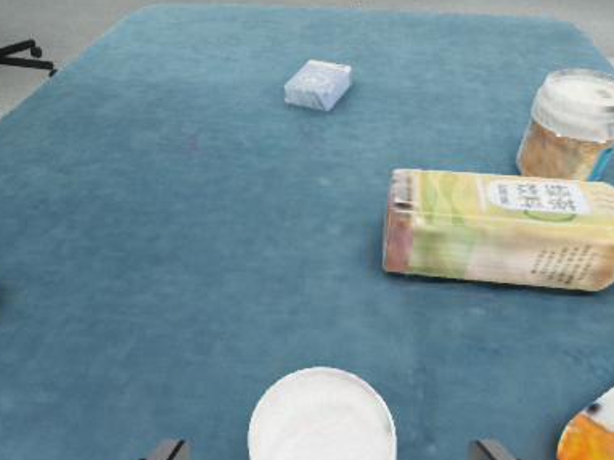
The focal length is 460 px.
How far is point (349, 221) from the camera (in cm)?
37.2
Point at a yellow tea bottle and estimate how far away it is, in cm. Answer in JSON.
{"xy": [479, 238], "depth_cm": 28.9}
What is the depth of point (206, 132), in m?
0.472
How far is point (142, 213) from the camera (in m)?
0.380
